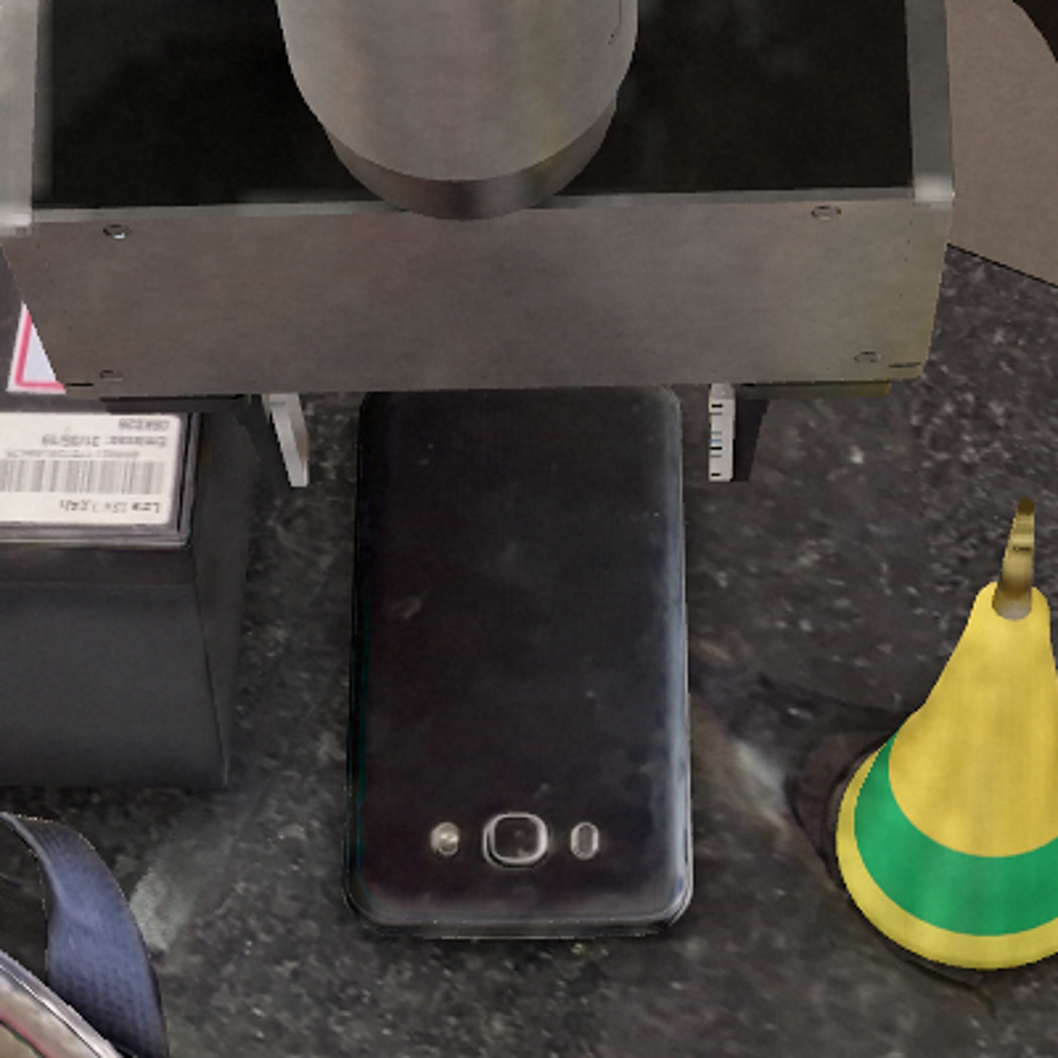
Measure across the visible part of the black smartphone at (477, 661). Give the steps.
Physical span ≈ 7.6 cm
Edges: (349, 661), (687, 661)
Span in pixels = 687 - 349 = 338 px
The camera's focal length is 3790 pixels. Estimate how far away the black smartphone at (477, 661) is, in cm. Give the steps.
Depth = focal length · physical span / span in pixels = 3790 · 7.6 / 338 = 85.2 cm
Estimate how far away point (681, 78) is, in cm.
57.6
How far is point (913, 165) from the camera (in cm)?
56.8
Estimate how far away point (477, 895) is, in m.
0.816
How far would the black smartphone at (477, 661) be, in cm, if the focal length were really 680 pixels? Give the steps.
Depth = focal length · physical span / span in pixels = 680 · 7.6 / 338 = 15.3 cm
